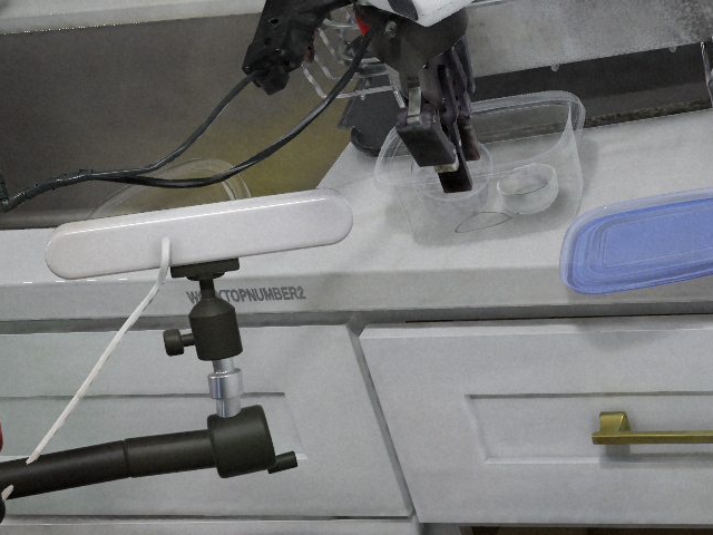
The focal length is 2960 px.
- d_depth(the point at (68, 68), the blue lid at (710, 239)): 0.77 meters
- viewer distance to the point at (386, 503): 2.38 meters
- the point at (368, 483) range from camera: 2.38 meters
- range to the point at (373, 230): 2.29 meters
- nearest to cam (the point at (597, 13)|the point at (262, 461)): the point at (262, 461)
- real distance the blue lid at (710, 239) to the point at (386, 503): 0.41 meters
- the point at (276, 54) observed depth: 2.04 meters
